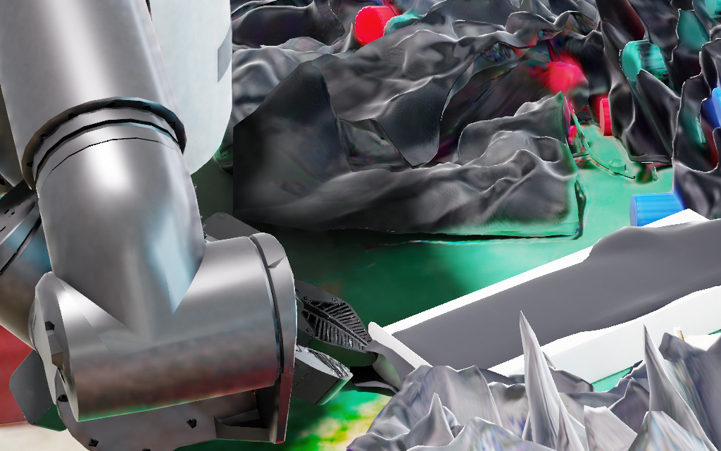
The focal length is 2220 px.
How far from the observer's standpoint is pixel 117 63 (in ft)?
3.632

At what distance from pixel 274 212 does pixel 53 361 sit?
963 millimetres

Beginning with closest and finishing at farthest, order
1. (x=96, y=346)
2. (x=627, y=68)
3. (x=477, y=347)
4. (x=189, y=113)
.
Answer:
(x=96, y=346), (x=189, y=113), (x=477, y=347), (x=627, y=68)

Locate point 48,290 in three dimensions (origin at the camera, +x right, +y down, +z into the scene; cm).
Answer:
(-15.1, 3.2, 107.5)

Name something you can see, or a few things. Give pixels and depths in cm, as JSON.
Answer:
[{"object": "crumpled black bag", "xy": [339, 167], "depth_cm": 209.7}]

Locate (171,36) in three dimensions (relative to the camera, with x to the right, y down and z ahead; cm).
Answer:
(-12.0, -12.0, 141.2)

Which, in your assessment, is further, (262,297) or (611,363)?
(611,363)

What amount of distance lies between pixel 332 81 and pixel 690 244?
404 mm

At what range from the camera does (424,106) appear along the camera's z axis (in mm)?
2009

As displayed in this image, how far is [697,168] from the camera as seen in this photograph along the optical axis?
1937 millimetres

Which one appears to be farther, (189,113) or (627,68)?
(627,68)

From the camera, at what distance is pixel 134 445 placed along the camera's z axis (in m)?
1.174

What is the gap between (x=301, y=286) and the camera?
1771mm

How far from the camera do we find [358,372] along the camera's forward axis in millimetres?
1771

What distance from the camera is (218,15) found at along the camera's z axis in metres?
1.462

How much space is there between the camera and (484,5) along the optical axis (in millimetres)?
2124

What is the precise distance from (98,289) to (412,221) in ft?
3.038

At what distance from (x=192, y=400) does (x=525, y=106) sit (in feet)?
3.399
